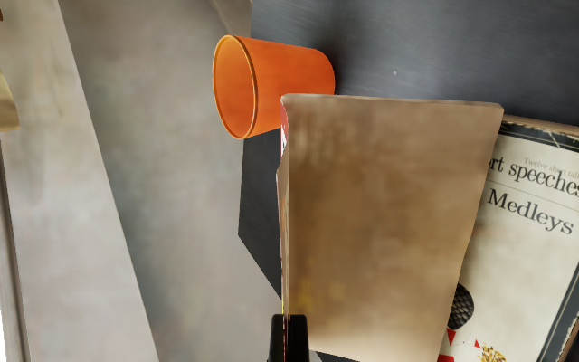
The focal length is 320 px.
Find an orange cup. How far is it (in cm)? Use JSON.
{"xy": [261, 65], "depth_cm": 21.8}
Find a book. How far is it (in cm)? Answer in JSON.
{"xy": [388, 272], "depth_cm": 19.3}
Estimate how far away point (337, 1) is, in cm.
24.8
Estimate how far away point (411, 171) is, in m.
0.165
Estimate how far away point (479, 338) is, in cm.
18.9
